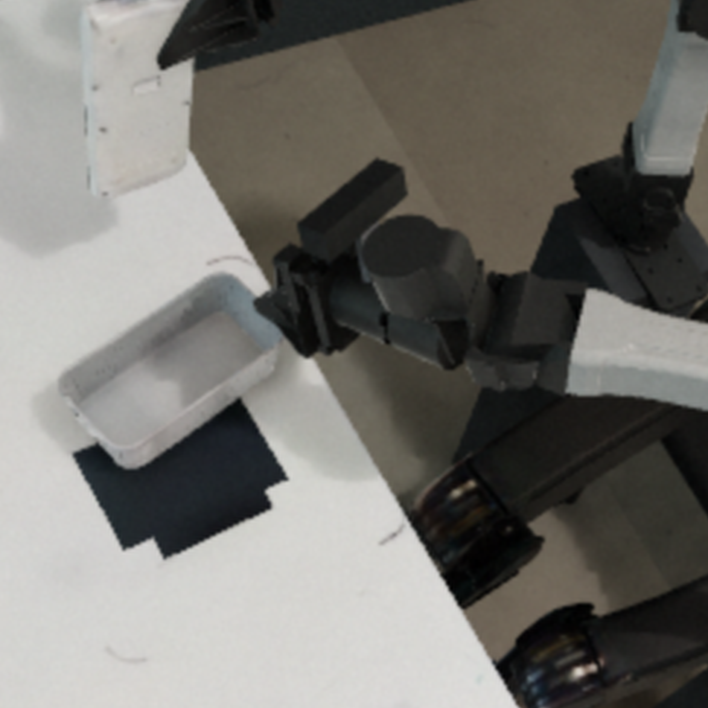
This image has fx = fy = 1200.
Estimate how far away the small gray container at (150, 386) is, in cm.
102.9
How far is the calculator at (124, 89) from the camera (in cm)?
96.0
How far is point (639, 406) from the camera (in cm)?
141.0
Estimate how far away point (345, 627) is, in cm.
102.2
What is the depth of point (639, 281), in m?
1.312
